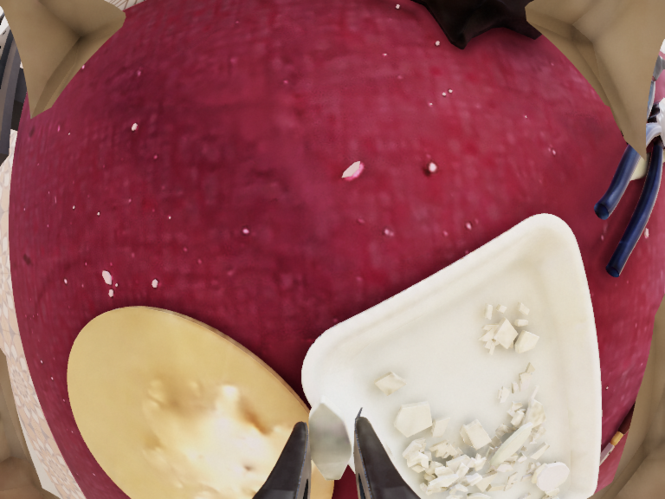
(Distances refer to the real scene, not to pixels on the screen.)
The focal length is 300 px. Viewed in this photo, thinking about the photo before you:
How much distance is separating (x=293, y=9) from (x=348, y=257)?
0.150 m

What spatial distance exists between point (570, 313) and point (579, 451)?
12.6cm

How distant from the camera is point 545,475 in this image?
0.126 m

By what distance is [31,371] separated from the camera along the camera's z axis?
0.148 meters

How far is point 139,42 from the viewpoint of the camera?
0.137m

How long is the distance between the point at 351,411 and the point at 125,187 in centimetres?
17.2

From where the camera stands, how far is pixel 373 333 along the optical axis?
12.3 centimetres

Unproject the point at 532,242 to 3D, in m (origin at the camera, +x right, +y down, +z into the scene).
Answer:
(0.095, -0.003, 0.118)

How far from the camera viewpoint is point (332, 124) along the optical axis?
13.7cm

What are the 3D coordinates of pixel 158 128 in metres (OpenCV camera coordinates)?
(-0.100, -0.069, 0.139)

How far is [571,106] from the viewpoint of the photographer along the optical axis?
13.2 centimetres

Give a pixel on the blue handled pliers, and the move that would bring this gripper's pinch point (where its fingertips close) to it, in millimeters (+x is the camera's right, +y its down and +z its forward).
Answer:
(632, 234), offset (193, -72, 30)

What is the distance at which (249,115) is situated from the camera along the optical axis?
0.137m

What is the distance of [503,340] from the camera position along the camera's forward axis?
0.425ft

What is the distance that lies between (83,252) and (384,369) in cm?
19.4
